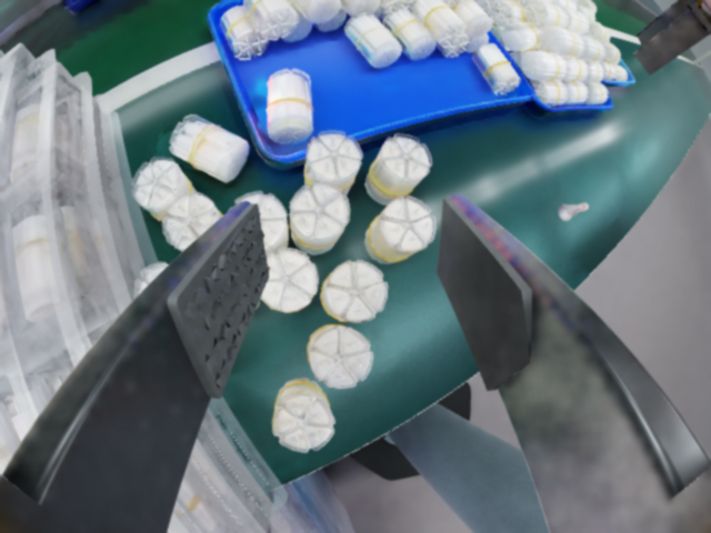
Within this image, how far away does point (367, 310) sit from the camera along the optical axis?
19.6cm

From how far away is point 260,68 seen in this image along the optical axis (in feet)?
0.871

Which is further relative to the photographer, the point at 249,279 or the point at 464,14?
the point at 464,14

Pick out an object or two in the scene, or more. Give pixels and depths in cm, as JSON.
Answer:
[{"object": "filled clear tray", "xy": [76, 227], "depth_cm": 12.9}]

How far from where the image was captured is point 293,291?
190 mm

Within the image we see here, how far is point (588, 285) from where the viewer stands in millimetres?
1209

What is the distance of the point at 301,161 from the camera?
0.812 ft

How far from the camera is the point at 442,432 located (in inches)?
23.26

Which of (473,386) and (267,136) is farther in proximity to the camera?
(473,386)

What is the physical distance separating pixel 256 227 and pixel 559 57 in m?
0.426

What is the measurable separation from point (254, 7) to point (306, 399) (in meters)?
0.334

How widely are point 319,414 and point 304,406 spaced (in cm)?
1.1

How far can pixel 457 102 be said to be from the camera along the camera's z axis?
0.993 feet

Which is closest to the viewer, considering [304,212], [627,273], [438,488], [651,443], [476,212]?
[651,443]

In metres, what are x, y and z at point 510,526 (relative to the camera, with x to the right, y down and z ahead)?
(0.211, 0.354, 0.281)

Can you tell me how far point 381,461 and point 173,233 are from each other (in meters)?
0.992

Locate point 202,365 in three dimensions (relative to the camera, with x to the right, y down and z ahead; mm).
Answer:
(-27, 18, 49)

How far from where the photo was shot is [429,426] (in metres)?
0.643
